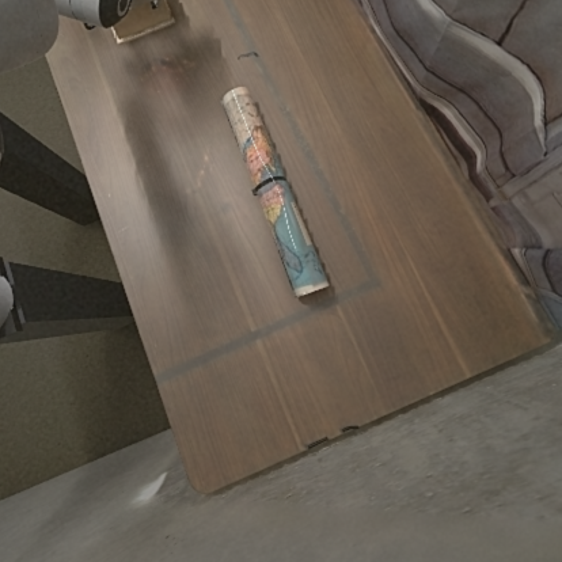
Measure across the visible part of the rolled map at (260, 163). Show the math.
Actual span ≈ 45.2 cm
Endpoints: (230, 90), (312, 291)
Span in the image = sqrt((312 - 230)^2 + (291 - 90)^2) = 217 px
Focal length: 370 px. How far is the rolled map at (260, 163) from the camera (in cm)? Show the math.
Distance from the camera = focal length * actual span / span in the image = 370 * 45.2 / 217 = 77.1 cm
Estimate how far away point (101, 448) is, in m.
1.533
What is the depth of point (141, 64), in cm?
90.0
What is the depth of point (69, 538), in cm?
79.8
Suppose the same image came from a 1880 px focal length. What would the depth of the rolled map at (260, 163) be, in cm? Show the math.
Distance from the camera = focal length * actual span / span in the image = 1880 * 45.2 / 217 = 391.6 cm
